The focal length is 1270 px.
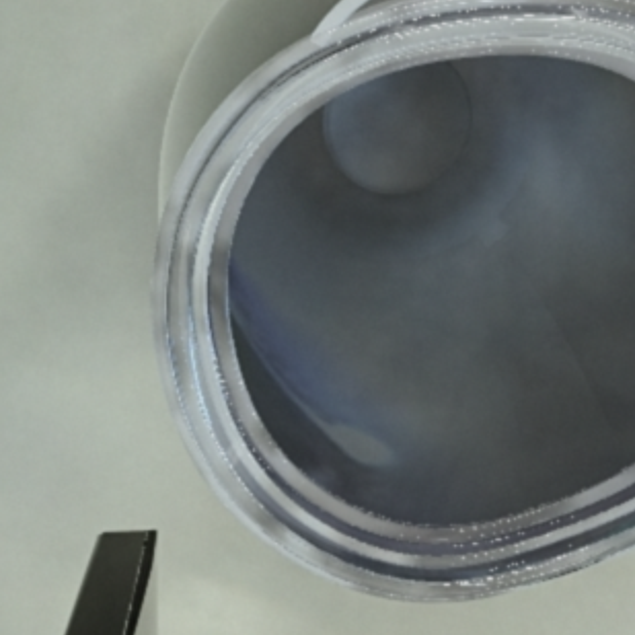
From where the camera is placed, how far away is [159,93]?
0.258 metres

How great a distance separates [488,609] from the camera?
0.308m

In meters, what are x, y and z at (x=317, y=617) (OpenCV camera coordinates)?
(0.000, 0.073, 0.307)

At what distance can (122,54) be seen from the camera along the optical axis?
0.254 m

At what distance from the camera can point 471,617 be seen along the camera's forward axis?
30.9cm

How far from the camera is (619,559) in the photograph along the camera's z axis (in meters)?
0.304

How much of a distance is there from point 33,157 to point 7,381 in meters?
0.052

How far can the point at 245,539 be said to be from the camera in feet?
0.976

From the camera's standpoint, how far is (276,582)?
11.91 inches

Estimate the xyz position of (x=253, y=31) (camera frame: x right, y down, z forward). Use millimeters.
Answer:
(-8, -38, 169)

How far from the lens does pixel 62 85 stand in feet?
0.841

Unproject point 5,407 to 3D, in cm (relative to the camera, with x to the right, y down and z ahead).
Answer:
(-7.0, 2.0, 28.2)

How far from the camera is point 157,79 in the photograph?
0.842 feet
